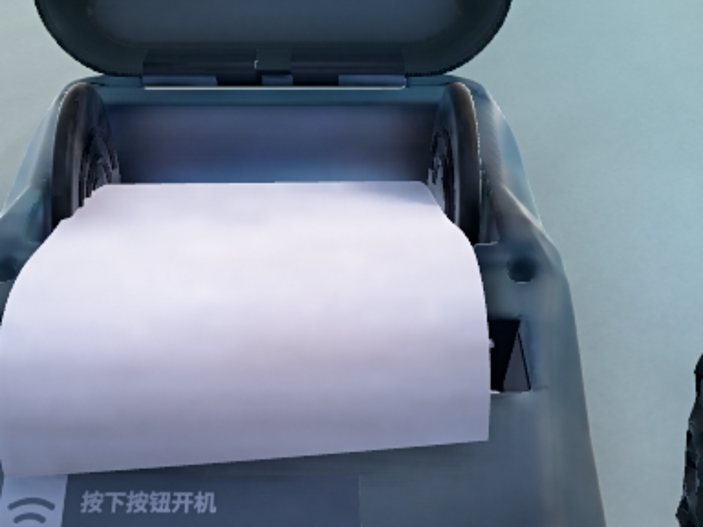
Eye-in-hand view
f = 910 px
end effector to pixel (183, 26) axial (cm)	10
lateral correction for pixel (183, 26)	left
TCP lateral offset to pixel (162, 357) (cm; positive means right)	-1
